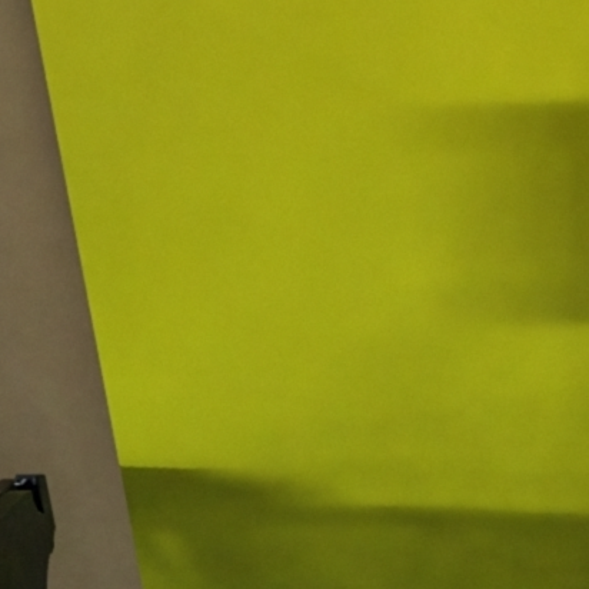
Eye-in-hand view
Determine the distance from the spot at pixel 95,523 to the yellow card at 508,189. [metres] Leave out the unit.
0.099

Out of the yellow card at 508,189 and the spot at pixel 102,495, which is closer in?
yellow card at 508,189

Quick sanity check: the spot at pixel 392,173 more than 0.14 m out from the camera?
no

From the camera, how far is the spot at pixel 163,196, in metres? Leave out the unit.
0.087

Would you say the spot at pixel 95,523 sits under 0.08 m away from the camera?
no

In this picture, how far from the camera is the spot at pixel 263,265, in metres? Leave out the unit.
0.090

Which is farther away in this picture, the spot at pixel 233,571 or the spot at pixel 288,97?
spot at pixel 233,571

